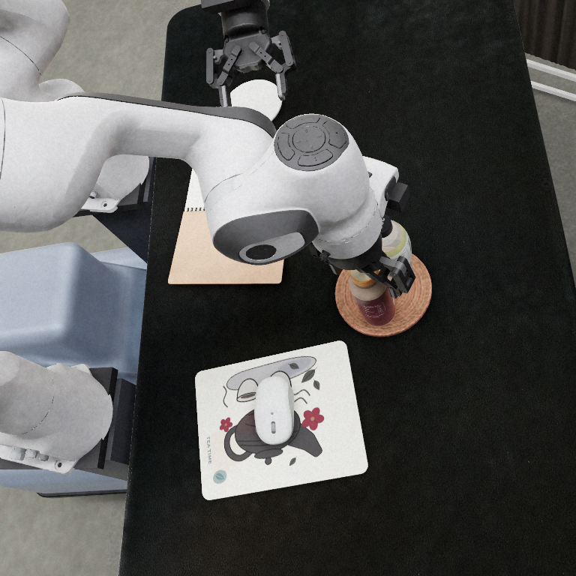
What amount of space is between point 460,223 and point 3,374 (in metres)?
0.73

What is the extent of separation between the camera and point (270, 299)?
42.14 inches

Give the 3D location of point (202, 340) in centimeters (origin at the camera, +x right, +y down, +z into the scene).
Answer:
(-14.8, 9.1, 107.6)

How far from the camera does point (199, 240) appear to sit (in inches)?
45.21

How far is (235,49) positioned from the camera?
3.300 ft

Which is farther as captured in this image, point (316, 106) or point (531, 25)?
point (531, 25)

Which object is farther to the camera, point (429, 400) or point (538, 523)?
point (429, 400)

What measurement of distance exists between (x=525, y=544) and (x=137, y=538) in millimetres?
570

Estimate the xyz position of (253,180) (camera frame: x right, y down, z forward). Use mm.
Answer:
(-34, -106, 615)

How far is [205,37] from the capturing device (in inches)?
53.98

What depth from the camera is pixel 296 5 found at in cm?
133.1

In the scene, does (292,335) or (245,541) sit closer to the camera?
(245,541)

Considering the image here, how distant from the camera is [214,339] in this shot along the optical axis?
42.15 inches

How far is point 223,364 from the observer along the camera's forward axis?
104.8 centimetres

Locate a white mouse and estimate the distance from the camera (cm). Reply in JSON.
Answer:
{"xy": [281, 426], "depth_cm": 95.0}

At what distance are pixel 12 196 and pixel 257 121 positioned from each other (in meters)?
0.28

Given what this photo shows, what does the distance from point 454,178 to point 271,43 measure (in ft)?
1.24

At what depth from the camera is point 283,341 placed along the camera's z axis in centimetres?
103.2
